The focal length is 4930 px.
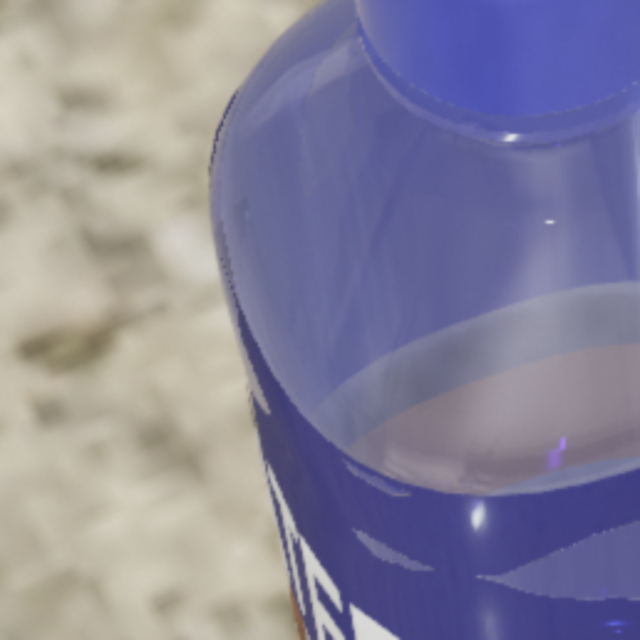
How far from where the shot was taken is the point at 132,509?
60.1 cm

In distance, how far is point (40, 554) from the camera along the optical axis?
59.8 cm

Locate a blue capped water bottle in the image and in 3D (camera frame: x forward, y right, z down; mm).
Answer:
(544, 435), at (444, 20, 10)

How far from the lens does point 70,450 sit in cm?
60.7

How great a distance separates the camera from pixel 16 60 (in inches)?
25.27

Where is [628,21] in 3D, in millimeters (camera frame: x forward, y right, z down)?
(422, 26, -26)

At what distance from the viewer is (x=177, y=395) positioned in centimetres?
61.0

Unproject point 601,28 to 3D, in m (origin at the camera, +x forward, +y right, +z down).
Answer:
(0.421, 0.024, -0.025)

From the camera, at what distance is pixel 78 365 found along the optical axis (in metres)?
0.61

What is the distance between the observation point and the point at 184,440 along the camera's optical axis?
23.85 inches

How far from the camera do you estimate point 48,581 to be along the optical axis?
596 millimetres
